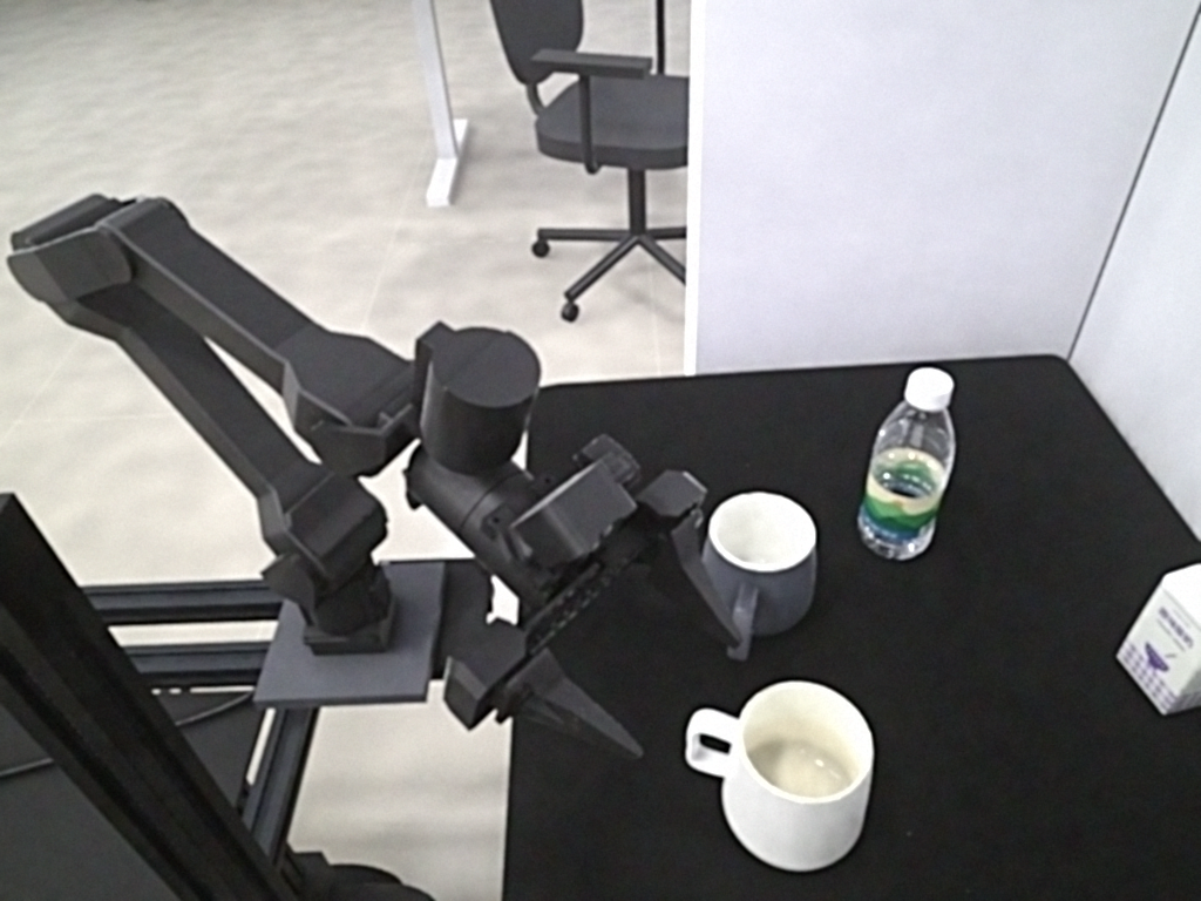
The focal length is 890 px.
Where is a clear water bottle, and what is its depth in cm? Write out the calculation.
Pixel: (917, 465)
Edges: (872, 454), (948, 473)
Apparent span = √((948 - 872)² + (473 - 454)²) = 78 px
Actual span ≈ 6.0 cm
Distance from the camera = focal length · actual span / apparent span = 890 · 6.0 / 78 = 68.5 cm
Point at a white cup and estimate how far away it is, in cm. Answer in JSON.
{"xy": [789, 752], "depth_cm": 64.0}
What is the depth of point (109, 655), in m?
0.339
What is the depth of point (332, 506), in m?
0.650
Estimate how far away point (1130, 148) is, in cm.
83.1
